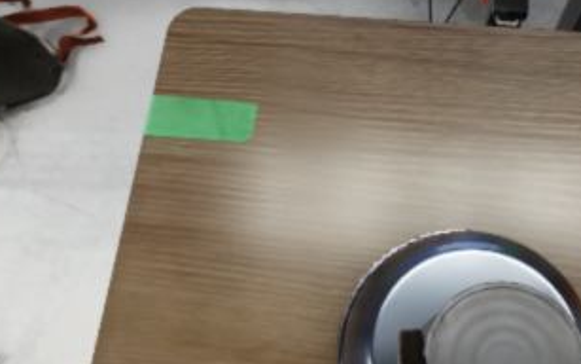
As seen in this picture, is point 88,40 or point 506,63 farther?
point 88,40

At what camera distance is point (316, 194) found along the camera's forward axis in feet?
0.94

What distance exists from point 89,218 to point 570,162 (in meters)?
0.98

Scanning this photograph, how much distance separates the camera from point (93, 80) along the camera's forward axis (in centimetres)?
118.7

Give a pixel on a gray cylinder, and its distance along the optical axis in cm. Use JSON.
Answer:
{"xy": [483, 363], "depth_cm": 13.4}

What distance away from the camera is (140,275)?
290 mm

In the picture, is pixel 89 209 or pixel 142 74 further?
pixel 142 74

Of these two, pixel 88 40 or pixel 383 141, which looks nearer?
pixel 383 141

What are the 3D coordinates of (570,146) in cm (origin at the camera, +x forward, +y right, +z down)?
(26.7, 14.3, -1.8)

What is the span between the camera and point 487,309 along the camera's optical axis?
0.454 feet

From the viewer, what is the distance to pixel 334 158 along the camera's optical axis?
0.951 ft

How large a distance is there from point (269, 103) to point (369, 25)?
0.07 meters

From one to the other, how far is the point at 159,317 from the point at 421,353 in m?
0.17

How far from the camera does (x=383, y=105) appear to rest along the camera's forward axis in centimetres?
29.4

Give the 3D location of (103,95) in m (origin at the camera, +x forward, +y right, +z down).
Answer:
(1.173, -0.366, -0.169)

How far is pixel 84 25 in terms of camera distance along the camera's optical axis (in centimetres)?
123.2

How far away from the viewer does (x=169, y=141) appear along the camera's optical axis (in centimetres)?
31.1

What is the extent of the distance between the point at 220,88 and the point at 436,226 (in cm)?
14.1
